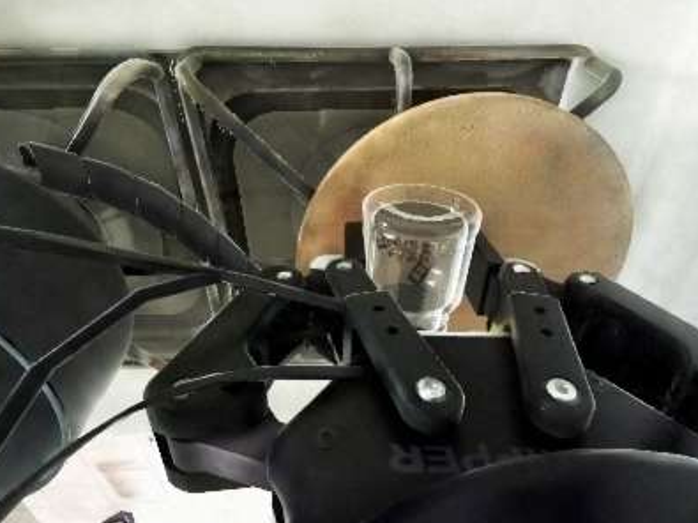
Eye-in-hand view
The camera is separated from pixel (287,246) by 11.1 inches.
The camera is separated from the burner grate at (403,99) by 7.0 inches.
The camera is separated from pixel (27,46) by 7.7 inches.
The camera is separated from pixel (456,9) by 7.6 inches.
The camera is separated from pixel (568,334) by 3.5 inches.
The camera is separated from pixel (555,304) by 3.9 inches.
